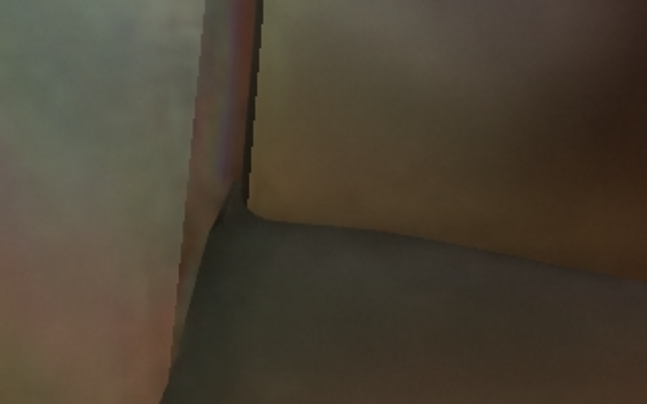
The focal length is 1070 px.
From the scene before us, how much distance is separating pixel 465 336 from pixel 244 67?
0.052m

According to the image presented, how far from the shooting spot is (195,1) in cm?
14.3

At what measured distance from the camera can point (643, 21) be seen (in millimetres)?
140

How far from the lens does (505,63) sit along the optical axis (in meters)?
0.141

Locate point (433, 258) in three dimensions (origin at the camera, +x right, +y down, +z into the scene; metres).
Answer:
(0.014, 0.007, 0.137)

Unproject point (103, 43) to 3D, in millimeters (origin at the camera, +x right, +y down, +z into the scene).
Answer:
(-28, -20, 139)

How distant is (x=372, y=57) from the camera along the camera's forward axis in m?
0.143

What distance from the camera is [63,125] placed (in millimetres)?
137

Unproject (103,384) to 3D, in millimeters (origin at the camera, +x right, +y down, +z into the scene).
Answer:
(-26, 22, 130)

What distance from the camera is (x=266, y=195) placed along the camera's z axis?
141 millimetres

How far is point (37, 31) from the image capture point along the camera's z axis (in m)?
0.141

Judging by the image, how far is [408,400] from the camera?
0.127m

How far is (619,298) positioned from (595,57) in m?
0.032

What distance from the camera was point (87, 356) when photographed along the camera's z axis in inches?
5.14
